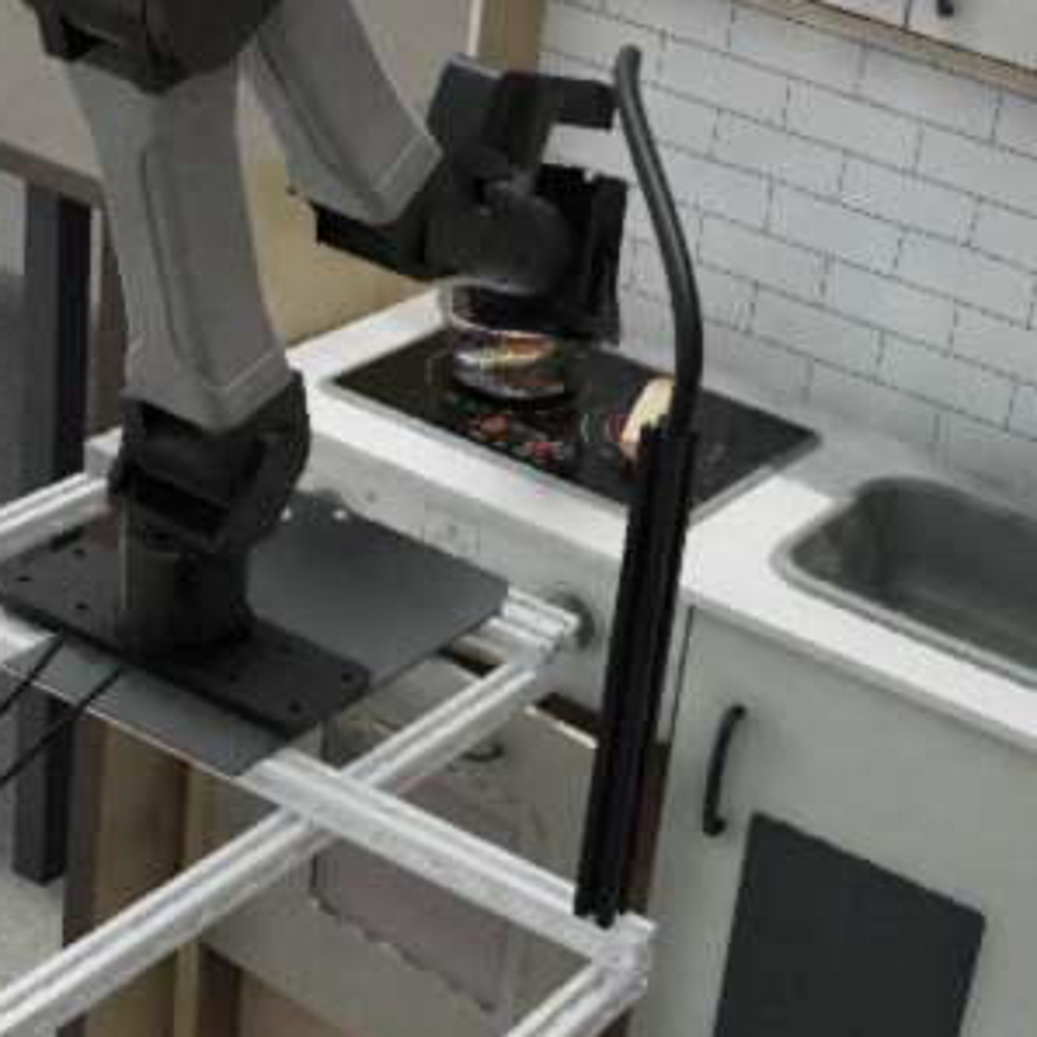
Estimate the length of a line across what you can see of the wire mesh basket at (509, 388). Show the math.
Real size ≈ 9.4 cm
Edge pixels: (442, 322), (570, 388)
Size in the image = sqrt((570 - 442)^2 + (388 - 322)^2) = 144 px
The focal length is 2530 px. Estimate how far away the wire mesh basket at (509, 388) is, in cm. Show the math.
Distance = focal length * real size / size in the image = 2530 * 9.4 / 144 = 165.2 cm
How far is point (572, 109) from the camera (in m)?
1.44
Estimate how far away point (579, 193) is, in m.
1.48
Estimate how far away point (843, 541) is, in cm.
160.1
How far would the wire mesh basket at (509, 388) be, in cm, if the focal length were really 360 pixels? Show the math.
Distance = focal length * real size / size in the image = 360 * 9.4 / 144 = 23.5 cm
